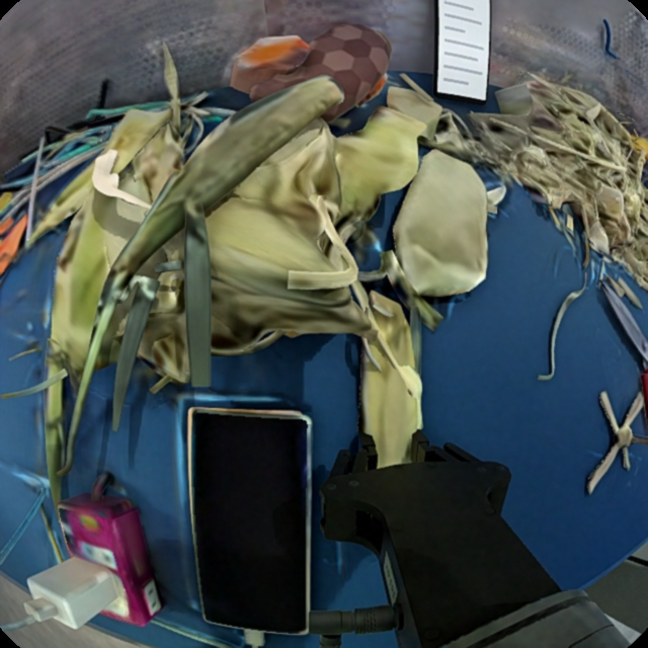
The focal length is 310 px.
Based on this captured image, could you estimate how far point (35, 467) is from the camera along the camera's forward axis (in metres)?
0.169

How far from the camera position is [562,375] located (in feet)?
0.635

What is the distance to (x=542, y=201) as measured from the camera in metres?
0.229

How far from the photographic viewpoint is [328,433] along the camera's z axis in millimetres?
186

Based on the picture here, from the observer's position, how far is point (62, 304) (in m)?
0.188

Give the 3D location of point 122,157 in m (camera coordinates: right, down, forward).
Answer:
(-0.176, -0.145, 0.198)

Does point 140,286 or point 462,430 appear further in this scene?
point 462,430

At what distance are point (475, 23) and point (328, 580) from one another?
55.0cm

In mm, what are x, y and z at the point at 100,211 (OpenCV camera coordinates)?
(-185, -94, 195)

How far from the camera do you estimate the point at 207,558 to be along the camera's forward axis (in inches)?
5.91

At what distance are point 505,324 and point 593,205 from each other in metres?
0.197

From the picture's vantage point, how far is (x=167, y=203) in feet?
0.475

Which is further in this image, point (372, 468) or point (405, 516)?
point (372, 468)

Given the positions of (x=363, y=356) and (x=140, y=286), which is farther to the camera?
(x=363, y=356)

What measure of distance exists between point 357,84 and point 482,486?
29.6 cm

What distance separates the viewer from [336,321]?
12.9cm

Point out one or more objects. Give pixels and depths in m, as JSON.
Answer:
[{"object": "broad pale husk", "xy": [459, 251], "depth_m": 0.204}, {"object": "long green rolled husk", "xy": [223, 155], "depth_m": 0.153}, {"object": "black phone", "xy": [248, 582], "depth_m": 0.146}, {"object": "lit phone", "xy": [452, 46], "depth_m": 0.224}, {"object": "magenta power strip", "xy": [93, 517], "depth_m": 0.132}]

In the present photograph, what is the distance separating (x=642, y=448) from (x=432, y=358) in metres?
0.273
